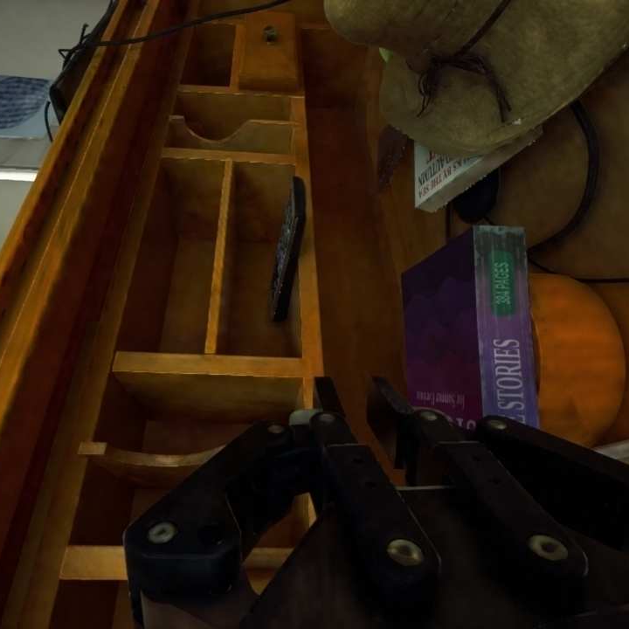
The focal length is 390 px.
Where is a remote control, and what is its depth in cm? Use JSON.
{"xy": [281, 273], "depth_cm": 40.8}
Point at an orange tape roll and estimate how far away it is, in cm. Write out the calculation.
Location: (571, 348)
Edge pixels: (534, 362), (625, 355)
Size in the image = √((625 − 534)² + (362 − 355)²) = 91 px
Real size ≈ 4.9 cm
Distance from the camera = focal length × real size / size in the image = 390 × 4.9 / 91 = 21.0 cm
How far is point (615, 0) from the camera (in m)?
0.202
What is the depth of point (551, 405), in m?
0.213
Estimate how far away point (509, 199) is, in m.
0.316
